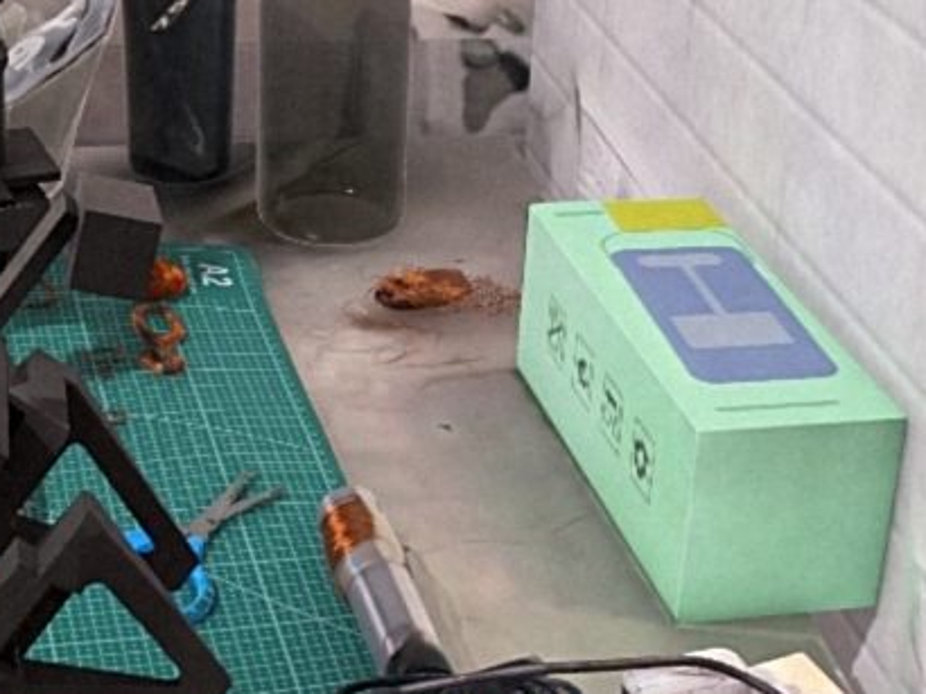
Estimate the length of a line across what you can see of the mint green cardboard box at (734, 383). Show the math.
True size ~ 15.7 cm
Edges: (583, 479), (824, 328)
Size in the image = sqrt((824 - 583)**2 + (479 - 328)**2) = 284 px
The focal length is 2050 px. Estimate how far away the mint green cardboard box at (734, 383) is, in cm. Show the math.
Depth = focal length * true size / size in the image = 2050 * 15.7 / 284 = 113.3 cm
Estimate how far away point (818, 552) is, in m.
1.00
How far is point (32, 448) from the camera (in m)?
0.61
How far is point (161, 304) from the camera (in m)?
1.26
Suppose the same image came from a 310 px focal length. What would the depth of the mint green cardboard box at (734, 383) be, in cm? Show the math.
Depth = focal length * true size / size in the image = 310 * 15.7 / 284 = 17.1 cm
